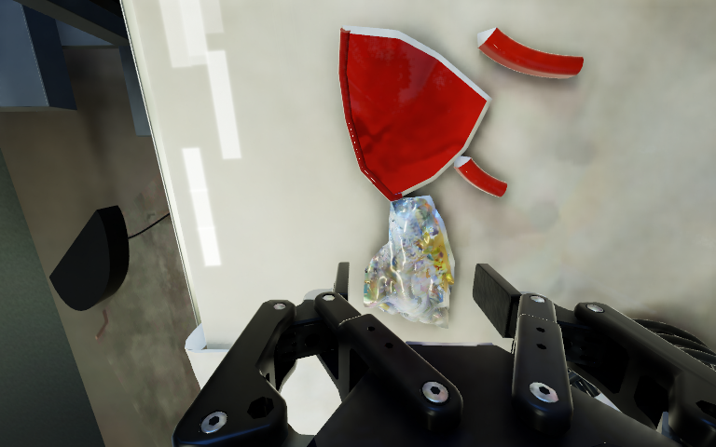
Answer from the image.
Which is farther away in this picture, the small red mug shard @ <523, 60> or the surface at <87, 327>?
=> surface at <87, 327>
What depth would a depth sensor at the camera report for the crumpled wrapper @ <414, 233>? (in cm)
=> 16.5
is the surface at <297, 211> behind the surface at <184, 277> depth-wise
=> no
